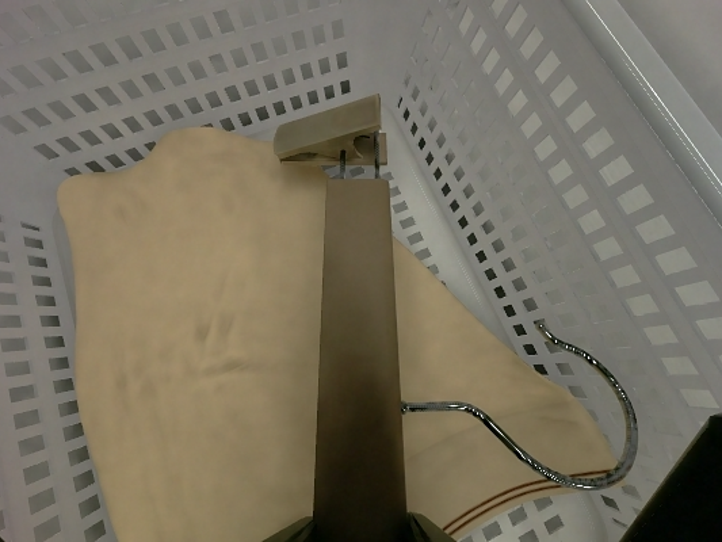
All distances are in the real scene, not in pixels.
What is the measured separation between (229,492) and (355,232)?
0.124 m

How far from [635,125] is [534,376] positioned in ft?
0.342

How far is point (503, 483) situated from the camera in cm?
14.7

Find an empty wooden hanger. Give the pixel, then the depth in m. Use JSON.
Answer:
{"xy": [348, 466], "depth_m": 0.097}

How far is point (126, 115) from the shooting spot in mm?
159

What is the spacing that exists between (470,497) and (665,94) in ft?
0.560

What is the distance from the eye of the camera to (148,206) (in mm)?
170

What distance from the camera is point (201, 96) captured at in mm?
164

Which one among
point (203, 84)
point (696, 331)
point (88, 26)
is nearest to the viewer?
point (696, 331)

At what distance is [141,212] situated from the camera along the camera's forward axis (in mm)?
169

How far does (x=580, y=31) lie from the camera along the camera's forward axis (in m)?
0.090

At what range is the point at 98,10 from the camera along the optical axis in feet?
0.730

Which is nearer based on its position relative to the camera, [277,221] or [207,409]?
[207,409]

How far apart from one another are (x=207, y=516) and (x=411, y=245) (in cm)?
15.6

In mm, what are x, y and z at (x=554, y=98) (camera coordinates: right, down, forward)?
(134, -118, 208)

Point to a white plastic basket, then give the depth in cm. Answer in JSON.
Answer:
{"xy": [12, 175], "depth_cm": 16.0}

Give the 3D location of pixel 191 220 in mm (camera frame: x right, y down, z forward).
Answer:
(-89, -27, 170)

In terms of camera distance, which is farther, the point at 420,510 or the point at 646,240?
the point at 646,240

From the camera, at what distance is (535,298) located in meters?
0.137
